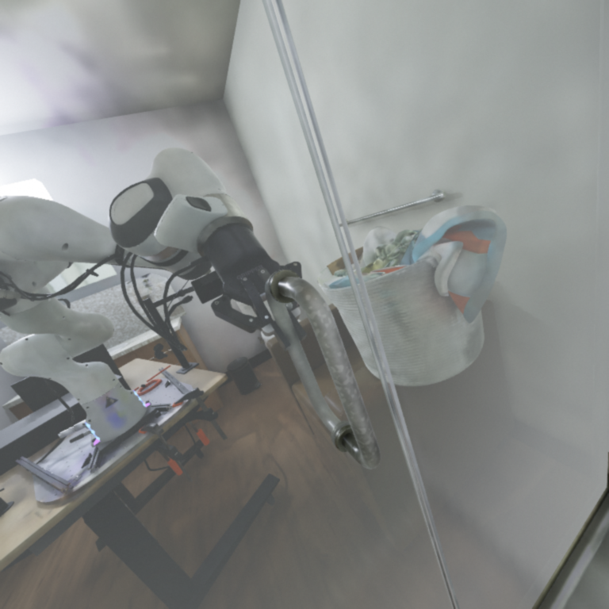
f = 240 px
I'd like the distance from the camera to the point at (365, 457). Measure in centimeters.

23.2 cm from the camera.

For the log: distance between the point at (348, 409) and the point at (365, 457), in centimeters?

Roughly 6.3 cm.

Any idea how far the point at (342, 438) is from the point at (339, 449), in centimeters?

Straight line: 1.4 cm.

